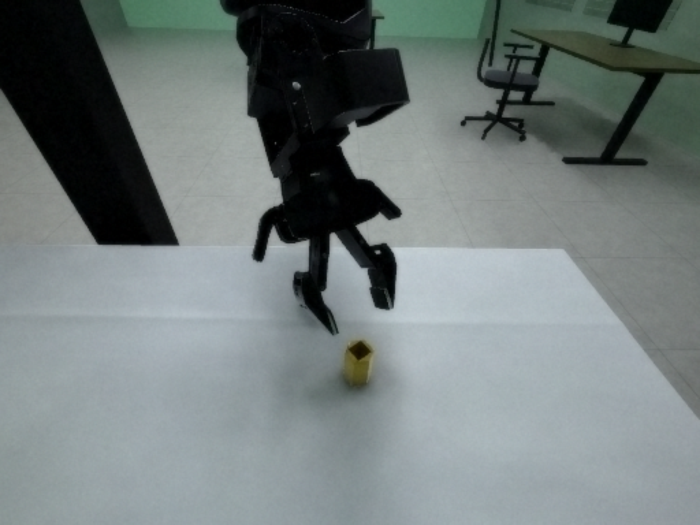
- For this image, determine the depth of the yellow sleeve near (353, 371). Answer in cm.
- The range from the camera to the yellow sleeve near (353, 371) is 32.0 cm.
- Estimate how far from the lens the surface at (313, 440) is. Answer in cm.
- The camera sees the surface at (313, 440) at a depth of 30.4 cm.
- Along the viewing direction, how far away is the surface at (145, 254)? Answer in cm.
- The z-distance from the camera to the surface at (145, 254) is 48.5 cm.
- the surface at (211, 270) or the surface at (338, 28) nearer to camera
- In the comparison between the surface at (211, 270) and the surface at (338, 28), the closer to the camera is the surface at (338, 28).
